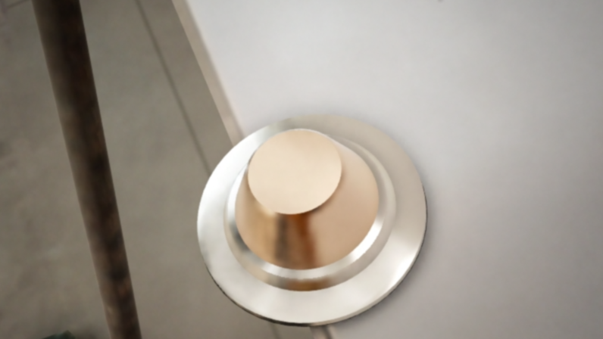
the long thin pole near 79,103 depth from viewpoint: 19.6 inches.
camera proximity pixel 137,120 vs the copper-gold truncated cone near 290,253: The copper-gold truncated cone near 290,253.
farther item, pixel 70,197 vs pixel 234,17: Pixel 70,197.
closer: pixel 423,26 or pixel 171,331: Pixel 423,26.
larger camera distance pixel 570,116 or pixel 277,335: Pixel 277,335.
